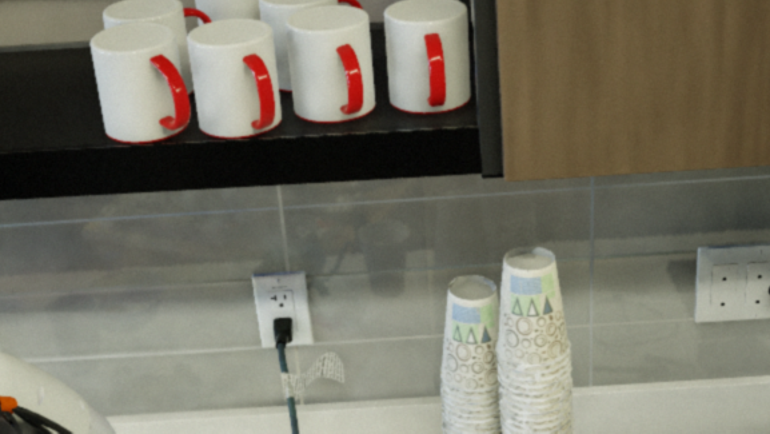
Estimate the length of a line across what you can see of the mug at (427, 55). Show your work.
Real span: about 8.0 cm
Endpoints: (387, 57), (468, 54)
Apparent span = sqrt((468 - 387)^2 + (57 - 54)^2) = 81 px
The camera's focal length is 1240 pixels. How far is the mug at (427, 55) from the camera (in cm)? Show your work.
Distance = focal length * real span / apparent span = 1240 * 8.0 / 81 = 122.5 cm
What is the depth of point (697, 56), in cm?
113.5
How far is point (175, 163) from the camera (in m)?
1.20
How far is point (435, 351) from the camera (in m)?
1.69
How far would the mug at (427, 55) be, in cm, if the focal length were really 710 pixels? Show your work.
Distance = focal length * real span / apparent span = 710 * 8.0 / 81 = 70.1 cm
